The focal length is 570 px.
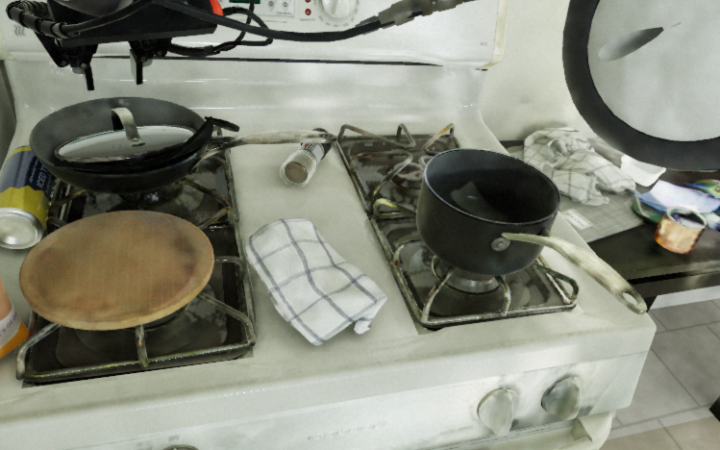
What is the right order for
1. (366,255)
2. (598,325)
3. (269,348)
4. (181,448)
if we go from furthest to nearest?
(366,255) > (598,325) > (269,348) > (181,448)

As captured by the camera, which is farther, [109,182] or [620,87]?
[109,182]

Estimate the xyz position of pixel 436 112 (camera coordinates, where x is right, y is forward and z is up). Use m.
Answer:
(0.143, 1.049, 0.208)

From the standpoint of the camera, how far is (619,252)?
1073 millimetres

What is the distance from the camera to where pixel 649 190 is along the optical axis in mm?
1281

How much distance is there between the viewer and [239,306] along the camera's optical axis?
641 mm

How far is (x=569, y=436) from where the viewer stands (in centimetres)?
71.8

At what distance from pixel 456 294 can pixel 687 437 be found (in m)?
1.370

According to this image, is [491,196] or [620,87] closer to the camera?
[620,87]

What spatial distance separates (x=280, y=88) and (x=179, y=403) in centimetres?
58.7

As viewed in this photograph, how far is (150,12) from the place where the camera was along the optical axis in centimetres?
51.8

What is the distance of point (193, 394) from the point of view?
1.711ft

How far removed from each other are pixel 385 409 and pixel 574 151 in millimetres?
873

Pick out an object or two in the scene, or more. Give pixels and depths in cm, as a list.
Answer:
- white checkered towel (331,298): 59.6 cm
- black saucepan (505,230): 60.6 cm
- round brown trivet (105,253): 61.0 cm
- grate (573,297): 67.9 cm

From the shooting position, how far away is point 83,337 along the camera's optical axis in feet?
1.987

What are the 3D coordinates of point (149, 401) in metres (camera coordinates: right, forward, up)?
(-0.187, 0.512, -0.158)

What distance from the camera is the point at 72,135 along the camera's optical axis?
0.783 m

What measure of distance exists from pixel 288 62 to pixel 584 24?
2.611 feet
